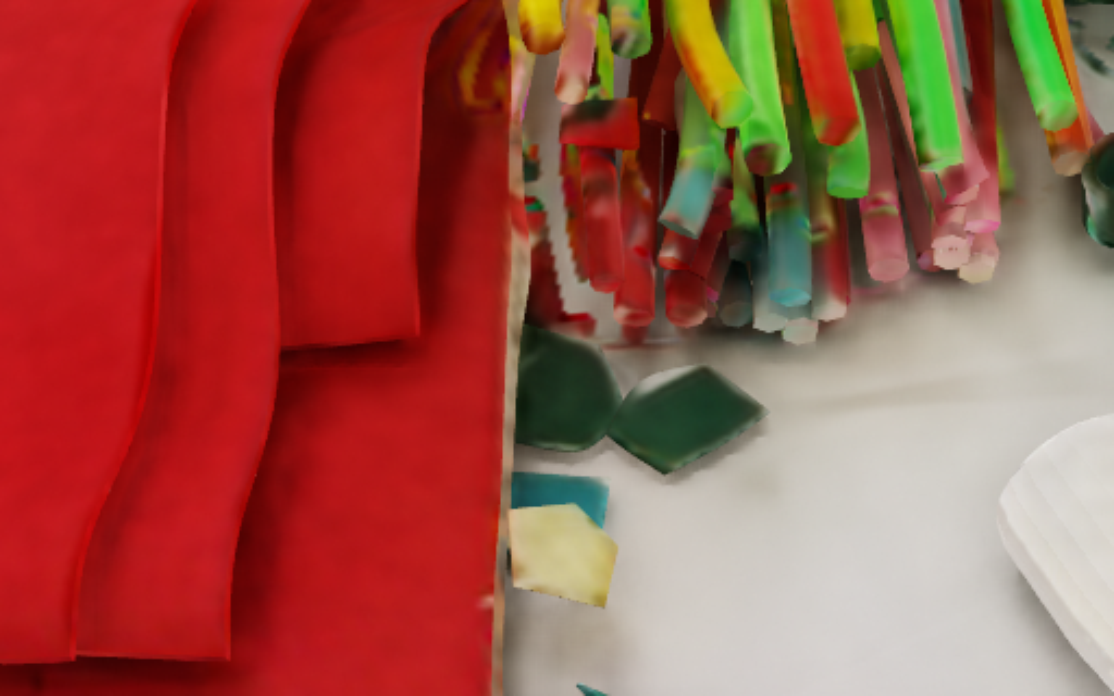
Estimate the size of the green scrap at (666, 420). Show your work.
True span ≈ 2.1 cm
Edges: (620, 446), (735, 384)
Apparent span = √((735 - 620)² + (446 - 384)²) = 131 px
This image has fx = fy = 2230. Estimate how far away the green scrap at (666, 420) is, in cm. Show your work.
Depth = focal length · true span / apparent span = 2230 · 2.1 / 131 = 35.7 cm
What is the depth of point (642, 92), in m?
0.379
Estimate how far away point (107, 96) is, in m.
0.357
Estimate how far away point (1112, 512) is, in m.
0.299
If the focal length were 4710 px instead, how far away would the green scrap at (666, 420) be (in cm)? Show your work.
Depth = focal length · true span / apparent span = 4710 · 2.1 / 131 = 75.5 cm
